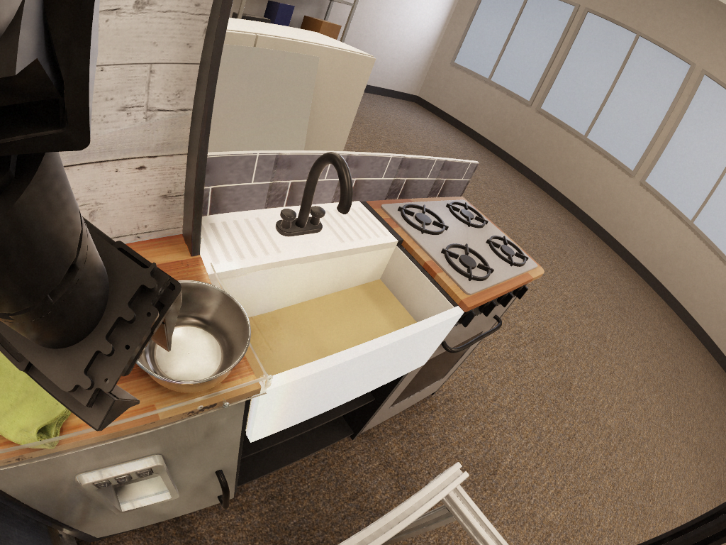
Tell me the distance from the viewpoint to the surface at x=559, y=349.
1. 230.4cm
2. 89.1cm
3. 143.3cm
3
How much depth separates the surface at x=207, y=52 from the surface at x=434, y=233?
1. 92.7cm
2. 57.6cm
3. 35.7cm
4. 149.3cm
3
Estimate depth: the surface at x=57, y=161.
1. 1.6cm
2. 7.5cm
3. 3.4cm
2
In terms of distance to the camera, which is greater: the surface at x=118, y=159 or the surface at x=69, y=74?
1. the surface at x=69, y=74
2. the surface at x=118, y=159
2
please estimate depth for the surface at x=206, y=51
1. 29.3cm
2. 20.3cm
1
